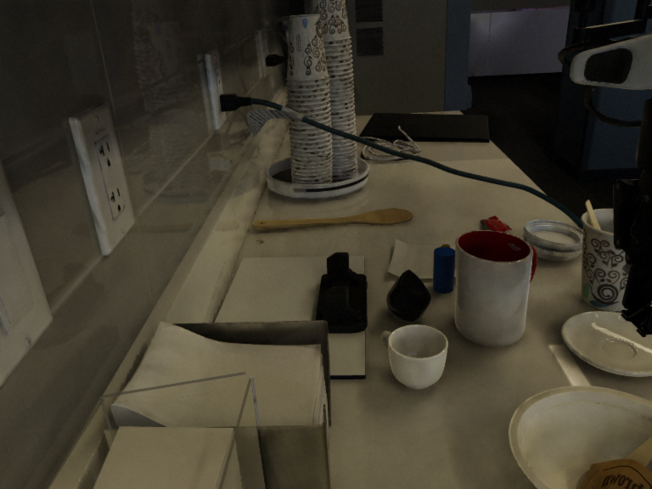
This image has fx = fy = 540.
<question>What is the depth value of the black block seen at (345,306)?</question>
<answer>67.0 cm</answer>
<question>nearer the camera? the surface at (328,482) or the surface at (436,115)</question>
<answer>the surface at (328,482)</answer>
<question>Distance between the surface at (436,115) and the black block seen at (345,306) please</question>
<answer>118.9 cm</answer>
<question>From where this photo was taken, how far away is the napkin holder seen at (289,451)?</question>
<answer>39.6 cm</answer>
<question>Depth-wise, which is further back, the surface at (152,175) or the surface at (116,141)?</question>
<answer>the surface at (152,175)</answer>
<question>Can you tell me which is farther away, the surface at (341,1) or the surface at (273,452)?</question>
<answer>the surface at (341,1)</answer>
